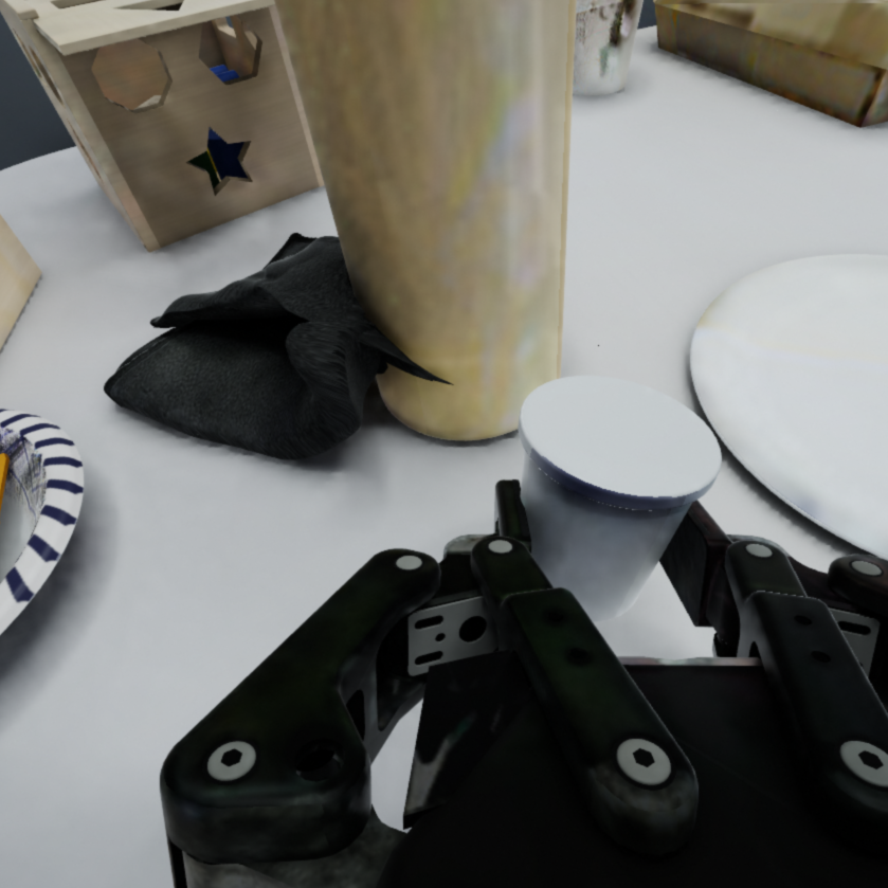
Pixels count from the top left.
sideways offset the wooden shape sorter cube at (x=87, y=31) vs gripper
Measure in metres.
Left 0.219 m.
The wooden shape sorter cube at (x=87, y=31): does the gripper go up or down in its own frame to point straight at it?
Up.
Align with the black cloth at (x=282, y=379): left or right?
Left.
